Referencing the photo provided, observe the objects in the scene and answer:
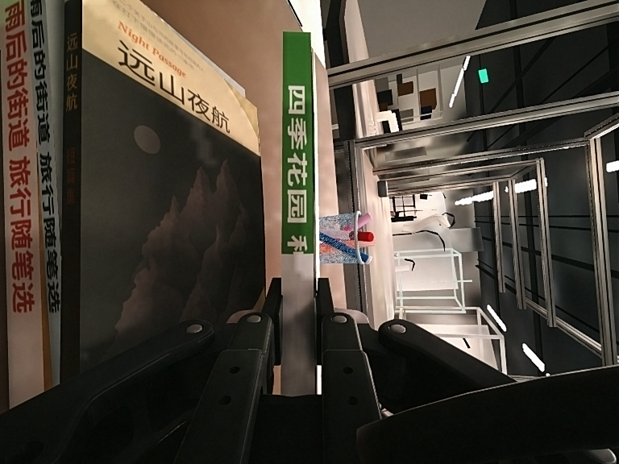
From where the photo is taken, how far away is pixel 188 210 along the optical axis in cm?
17.8

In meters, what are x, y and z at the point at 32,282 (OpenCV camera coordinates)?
(-0.122, 0.022, 0.126)

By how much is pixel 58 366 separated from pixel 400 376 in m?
0.14

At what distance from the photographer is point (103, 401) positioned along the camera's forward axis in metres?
0.07

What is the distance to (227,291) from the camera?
8.28 inches

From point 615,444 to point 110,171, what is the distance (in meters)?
0.17

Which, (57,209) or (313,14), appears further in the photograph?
(313,14)

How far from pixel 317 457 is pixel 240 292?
18.1 centimetres

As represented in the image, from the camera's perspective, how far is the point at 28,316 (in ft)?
0.42

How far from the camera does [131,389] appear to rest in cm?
7.3

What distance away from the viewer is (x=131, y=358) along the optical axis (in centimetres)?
7.8

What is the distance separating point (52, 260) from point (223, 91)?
0.17 metres

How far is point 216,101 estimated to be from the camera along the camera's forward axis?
0.710 feet

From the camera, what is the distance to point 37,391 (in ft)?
0.41

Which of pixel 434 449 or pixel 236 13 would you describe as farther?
pixel 236 13

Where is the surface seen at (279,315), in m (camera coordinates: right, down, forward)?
(-0.011, 0.031, 0.107)

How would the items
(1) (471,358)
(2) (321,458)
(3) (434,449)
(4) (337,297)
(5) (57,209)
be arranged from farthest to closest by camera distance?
(4) (337,297) > (5) (57,209) > (1) (471,358) > (2) (321,458) > (3) (434,449)
